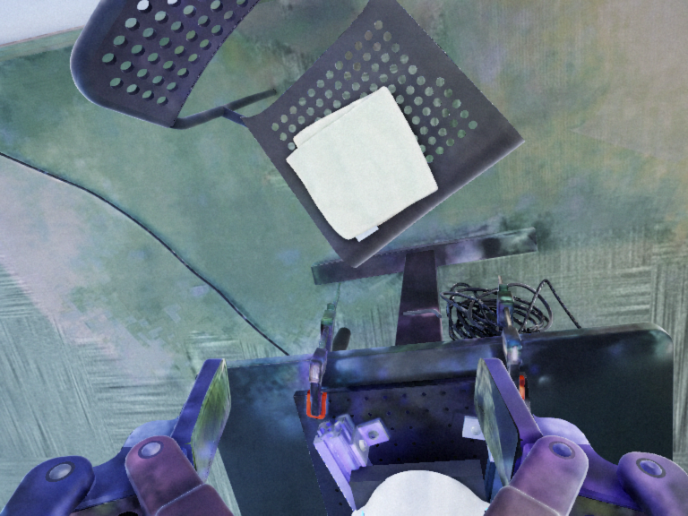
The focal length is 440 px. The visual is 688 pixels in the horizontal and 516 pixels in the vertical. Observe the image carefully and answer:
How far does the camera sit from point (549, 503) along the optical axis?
3.72 inches

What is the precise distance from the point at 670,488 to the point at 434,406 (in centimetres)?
48.7

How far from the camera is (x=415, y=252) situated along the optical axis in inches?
46.46

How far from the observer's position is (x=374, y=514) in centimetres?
52.1

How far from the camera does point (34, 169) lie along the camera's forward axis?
1370 millimetres

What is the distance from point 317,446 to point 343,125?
20.02 inches

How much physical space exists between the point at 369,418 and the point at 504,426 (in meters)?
0.488

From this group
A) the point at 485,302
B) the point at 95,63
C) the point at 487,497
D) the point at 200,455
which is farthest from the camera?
the point at 485,302

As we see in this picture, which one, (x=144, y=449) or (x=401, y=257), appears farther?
(x=401, y=257)

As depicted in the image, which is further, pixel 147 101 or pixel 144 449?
pixel 147 101

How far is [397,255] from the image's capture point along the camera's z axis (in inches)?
46.88

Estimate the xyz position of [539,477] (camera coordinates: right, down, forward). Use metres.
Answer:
(0.045, 0.050, 0.101)

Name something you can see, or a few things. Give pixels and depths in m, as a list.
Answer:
- cloth (382,154): 0.763 m
- black chair (90,72): 0.480 m

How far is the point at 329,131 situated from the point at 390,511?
0.577m

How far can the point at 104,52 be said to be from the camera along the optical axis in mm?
474

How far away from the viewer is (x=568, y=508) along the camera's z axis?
95 millimetres

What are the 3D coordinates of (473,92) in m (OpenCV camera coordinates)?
(0.210, -0.269, 0.716)

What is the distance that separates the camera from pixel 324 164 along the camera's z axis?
0.781 meters
